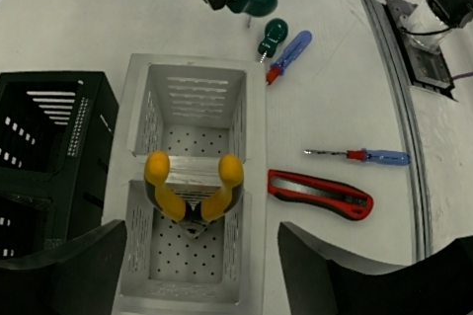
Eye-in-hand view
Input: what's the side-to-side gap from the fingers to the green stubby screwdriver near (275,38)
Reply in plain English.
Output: Close to 0.087 m to the right.
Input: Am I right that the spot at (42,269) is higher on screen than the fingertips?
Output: No.
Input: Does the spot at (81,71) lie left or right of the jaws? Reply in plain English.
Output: It's left for the spot at (81,71).
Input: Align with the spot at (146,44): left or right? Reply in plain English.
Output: Left, I think.
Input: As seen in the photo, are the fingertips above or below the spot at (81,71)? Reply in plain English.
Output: In the photo, the fingertips are below the spot at (81,71).
